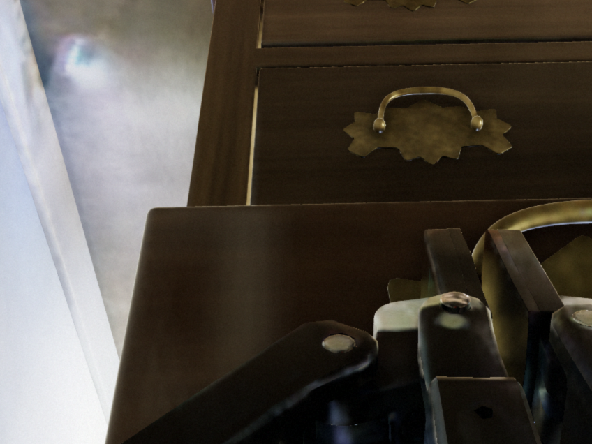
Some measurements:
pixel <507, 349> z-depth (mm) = 148
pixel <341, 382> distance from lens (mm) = 116
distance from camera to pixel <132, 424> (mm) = 165
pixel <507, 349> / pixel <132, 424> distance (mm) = 73
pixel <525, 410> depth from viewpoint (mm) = 98
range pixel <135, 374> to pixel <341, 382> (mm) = 70
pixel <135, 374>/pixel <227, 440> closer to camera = pixel <227, 440>
